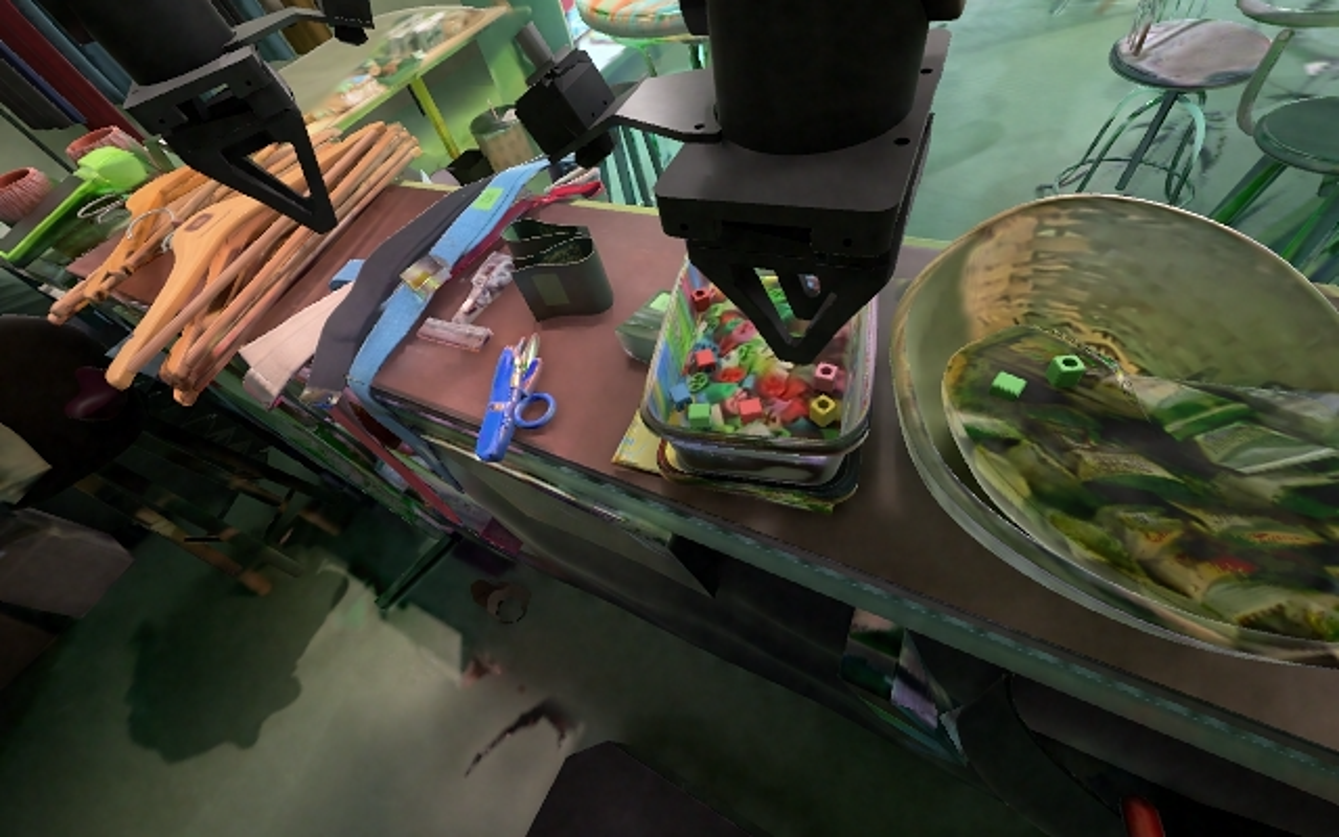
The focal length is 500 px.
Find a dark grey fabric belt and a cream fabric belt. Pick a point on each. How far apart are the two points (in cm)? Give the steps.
Dark grey fabric belt: pixel (365, 296), depth ~ 48.2 cm
Cream fabric belt: pixel (262, 383), depth ~ 47.7 cm
Gap across the image ~ 12.8 cm
Depth gap = 48.2 - 47.7 = 0.5 cm
Straight-line distance = sqrt(gap across the image**2 + depth gap**2) = sqrt(12.8**2 + 0.5**2) = 12.8 cm
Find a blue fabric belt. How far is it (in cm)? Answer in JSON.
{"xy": [501, 197], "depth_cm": 53.4}
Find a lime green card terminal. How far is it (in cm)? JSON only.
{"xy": [82, 185], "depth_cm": 75.9}
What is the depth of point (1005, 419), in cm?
23.3
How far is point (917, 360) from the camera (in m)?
0.312
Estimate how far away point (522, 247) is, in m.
0.442
